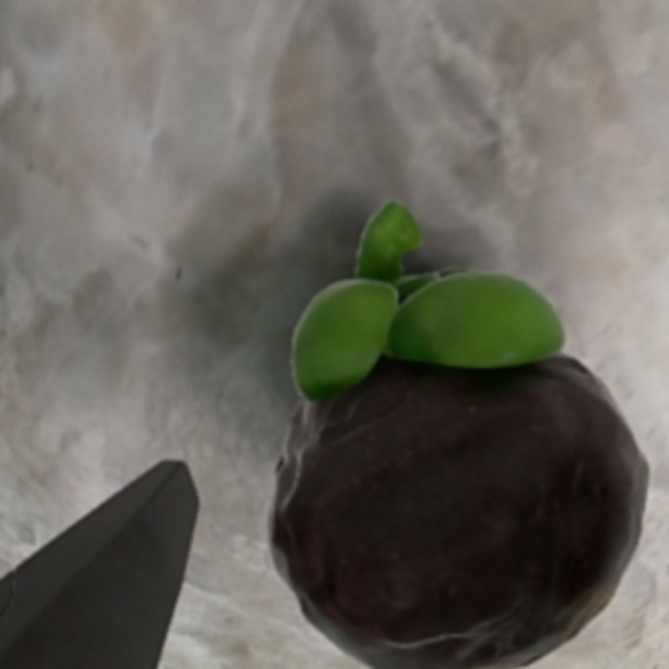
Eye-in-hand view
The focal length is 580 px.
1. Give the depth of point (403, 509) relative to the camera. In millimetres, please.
66
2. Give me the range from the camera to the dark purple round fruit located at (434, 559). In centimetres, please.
6.3
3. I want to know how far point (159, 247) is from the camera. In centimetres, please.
11.5
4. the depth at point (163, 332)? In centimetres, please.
12.4
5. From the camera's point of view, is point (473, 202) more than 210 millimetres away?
no
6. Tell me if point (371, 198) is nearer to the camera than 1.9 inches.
no
